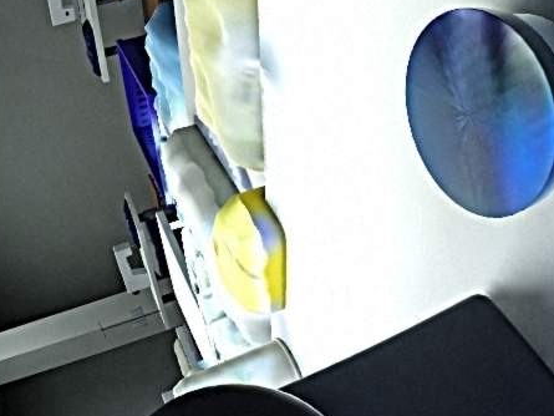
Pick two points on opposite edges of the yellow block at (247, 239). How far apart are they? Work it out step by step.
Actual size ≈ 14.1 cm
Edge pixels: (232, 195), (272, 313)
Apparent size = √((272 − 232)² + (313 − 195)²) = 125 px
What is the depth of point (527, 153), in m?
0.14
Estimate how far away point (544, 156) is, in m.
0.13
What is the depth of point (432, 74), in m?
0.17
